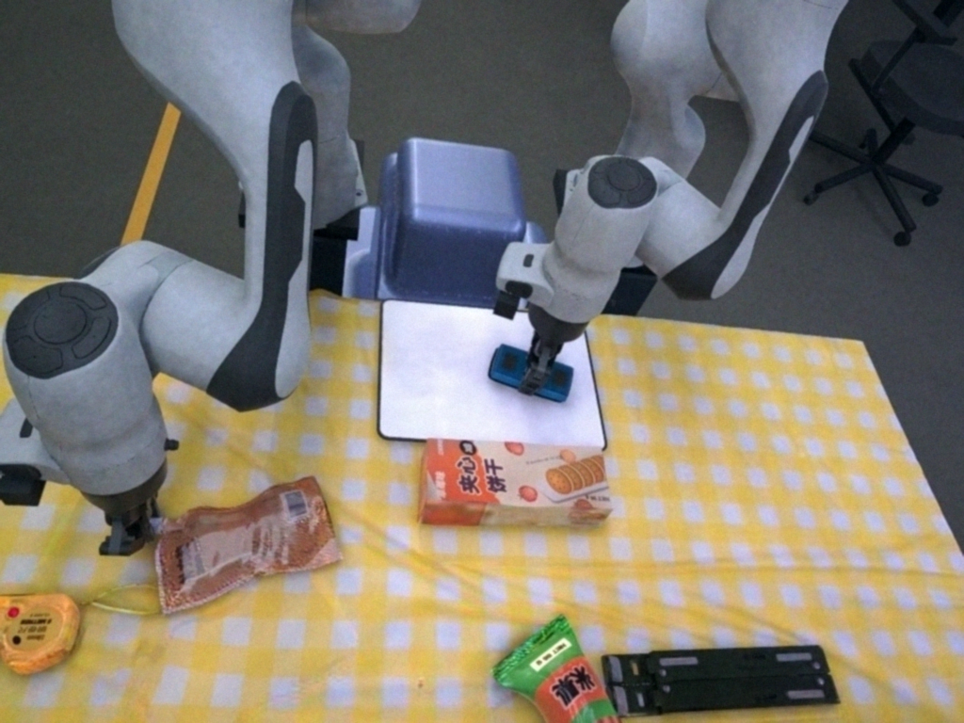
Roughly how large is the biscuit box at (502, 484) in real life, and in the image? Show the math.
Physical size: about 22.5 cm
Opposite edges: (419, 481), (608, 489)
Size in pixels = sqrt((608 - 419)^2 + (489 - 481)^2) = 189 px
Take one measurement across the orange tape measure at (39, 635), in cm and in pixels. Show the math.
Physical size: about 6.9 cm
Opposite edges: (39, 593), (39, 671)
Size in pixels = 671 - 593 = 78 px
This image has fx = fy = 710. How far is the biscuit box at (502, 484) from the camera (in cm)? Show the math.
Depth = focal length * physical size / size in pixels = 710 * 22.5 / 189 = 84.5 cm
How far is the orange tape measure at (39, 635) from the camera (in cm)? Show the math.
Depth = focal length * physical size / size in pixels = 710 * 6.9 / 78 = 62.8 cm
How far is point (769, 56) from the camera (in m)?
0.615
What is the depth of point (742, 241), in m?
0.721
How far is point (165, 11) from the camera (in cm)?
43.2
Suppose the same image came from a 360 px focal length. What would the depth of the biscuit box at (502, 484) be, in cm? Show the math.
Depth = focal length * physical size / size in pixels = 360 * 22.5 / 189 = 42.9 cm
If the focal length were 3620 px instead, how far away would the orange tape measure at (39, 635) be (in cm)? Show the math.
Depth = focal length * physical size / size in pixels = 3620 * 6.9 / 78 = 320.2 cm
